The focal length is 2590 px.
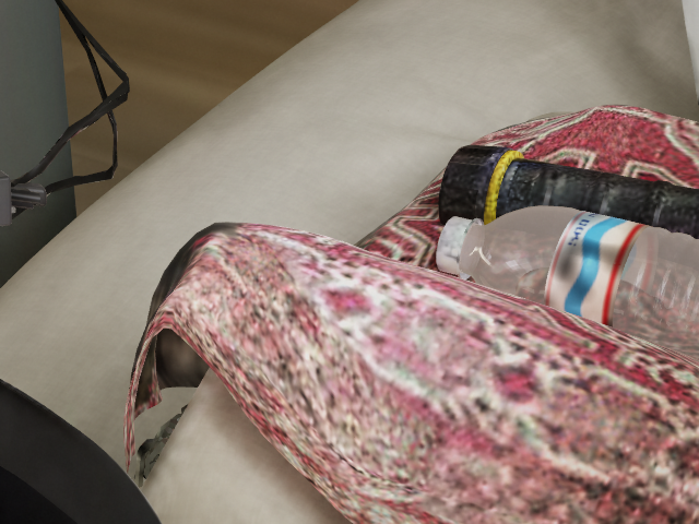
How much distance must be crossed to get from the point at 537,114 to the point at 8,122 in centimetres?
35.9

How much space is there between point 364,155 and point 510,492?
1.428 ft

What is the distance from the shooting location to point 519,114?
156.1cm

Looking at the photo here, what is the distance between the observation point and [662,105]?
161.2 cm

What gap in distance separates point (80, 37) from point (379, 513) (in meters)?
0.244

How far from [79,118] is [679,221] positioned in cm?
138.5

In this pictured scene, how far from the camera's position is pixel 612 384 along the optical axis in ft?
3.667

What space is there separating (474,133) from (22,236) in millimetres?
357

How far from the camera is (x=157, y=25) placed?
9.077 ft

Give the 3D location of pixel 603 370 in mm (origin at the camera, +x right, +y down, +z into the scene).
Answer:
(110, 47, 1123)

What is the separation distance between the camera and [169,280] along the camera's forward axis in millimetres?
1211

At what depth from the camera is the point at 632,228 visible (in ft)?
4.113

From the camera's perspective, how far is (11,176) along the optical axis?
1706mm

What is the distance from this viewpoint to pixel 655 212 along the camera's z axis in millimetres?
1297

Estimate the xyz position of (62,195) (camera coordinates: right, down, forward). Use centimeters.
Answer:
(-19.7, -4.5, 178.1)

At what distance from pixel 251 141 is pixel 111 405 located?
23.7 cm

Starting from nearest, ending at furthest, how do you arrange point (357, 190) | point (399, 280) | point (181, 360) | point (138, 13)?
point (399, 280) → point (181, 360) → point (357, 190) → point (138, 13)

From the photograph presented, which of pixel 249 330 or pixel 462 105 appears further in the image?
pixel 462 105

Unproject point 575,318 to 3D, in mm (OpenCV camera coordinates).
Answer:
(101, 25, 1159)

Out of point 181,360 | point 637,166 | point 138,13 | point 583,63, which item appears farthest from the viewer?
point 138,13

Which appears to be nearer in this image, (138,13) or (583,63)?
(583,63)

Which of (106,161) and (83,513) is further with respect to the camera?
(106,161)

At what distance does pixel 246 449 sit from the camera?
45.22 inches
